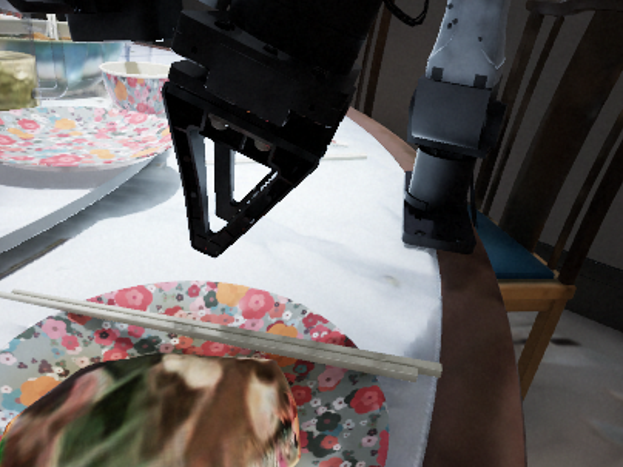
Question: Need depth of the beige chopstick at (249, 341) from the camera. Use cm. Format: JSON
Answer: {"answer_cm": 28.4}

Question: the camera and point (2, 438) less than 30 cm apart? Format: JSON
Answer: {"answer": true}

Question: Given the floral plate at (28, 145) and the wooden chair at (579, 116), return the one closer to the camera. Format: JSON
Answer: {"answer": "floral plate"}

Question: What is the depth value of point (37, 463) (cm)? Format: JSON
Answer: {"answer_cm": 21.2}

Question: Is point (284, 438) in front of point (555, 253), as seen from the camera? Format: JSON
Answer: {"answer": true}

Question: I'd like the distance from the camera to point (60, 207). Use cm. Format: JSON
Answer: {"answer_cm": 40.6}

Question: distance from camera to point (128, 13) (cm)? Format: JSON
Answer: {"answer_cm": 20.9}

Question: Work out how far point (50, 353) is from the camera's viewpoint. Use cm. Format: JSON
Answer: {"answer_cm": 27.7}

